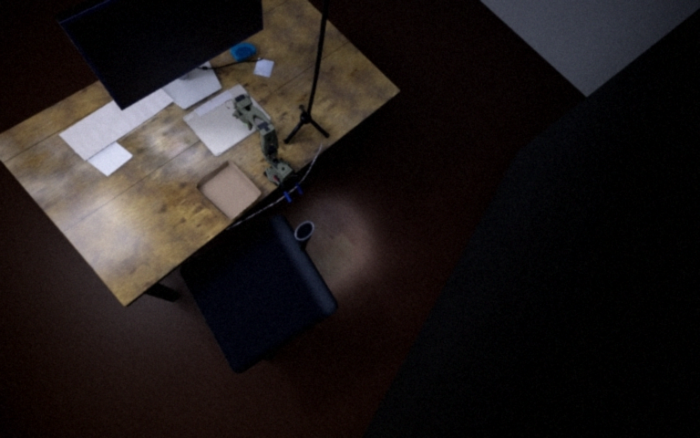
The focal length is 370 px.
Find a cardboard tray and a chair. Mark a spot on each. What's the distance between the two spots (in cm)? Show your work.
Cardboard tray: pixel (217, 188), depth ≈ 142.4 cm
Chair: pixel (258, 268), depth ≈ 150.1 cm
Gap in the image plane ≈ 34.9 cm
Depth gap = 150.1 - 142.4 = 7.7 cm
Total distance = √(gap in the image plane² + depth gap²) = √(34.9² + 7.7²) = 35.7 cm
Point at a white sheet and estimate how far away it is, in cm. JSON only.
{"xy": [105, 128], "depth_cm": 141.4}
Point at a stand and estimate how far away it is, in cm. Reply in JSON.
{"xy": [308, 119], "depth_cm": 146.7}
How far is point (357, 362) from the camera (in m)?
1.898
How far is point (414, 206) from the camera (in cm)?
222.0
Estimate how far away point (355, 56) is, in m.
1.732
